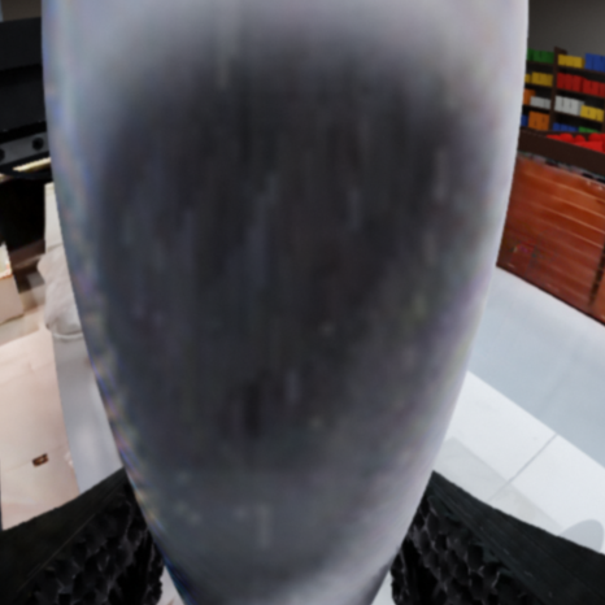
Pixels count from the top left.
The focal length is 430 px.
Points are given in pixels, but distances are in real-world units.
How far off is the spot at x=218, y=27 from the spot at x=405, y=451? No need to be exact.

4 centimetres

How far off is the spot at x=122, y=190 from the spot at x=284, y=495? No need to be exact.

3 centimetres

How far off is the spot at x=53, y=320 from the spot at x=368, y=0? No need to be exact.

88 centimetres

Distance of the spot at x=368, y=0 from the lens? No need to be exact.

2 centimetres

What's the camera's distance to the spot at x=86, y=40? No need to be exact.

2 centimetres

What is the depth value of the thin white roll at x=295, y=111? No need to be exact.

2 centimetres

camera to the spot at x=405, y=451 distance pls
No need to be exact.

4 centimetres

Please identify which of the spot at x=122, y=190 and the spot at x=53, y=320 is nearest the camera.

the spot at x=122, y=190

